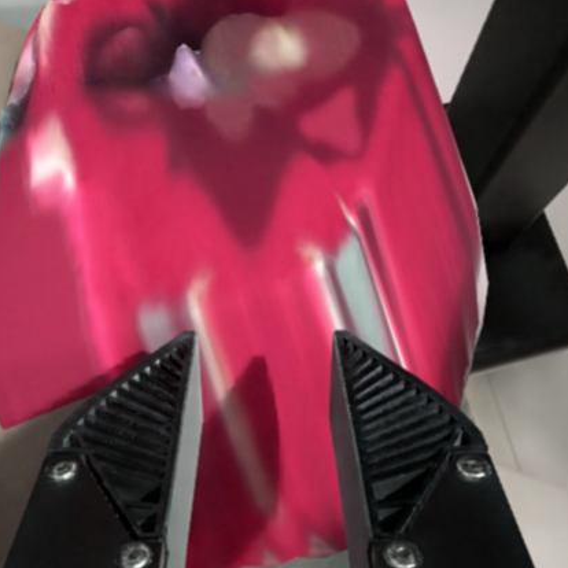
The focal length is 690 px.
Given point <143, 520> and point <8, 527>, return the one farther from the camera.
Between point <143, 520> and point <8, 527>, the object deeper in the scene is point <8, 527>.
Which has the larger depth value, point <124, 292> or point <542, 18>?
Comparing point <542, 18> and point <124, 292>, the more distant object is point <542, 18>.
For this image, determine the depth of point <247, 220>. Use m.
Point <247, 220> sits 0.200 metres from the camera.
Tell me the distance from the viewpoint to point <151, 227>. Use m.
In this image, the depth of point <151, 227> is roughly 0.194 metres.
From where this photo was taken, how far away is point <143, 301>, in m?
Seen from the camera, point <143, 301> lies at a depth of 0.188 metres.
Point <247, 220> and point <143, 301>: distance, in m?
From point <247, 220> to point <143, 301> it is 0.038 metres.
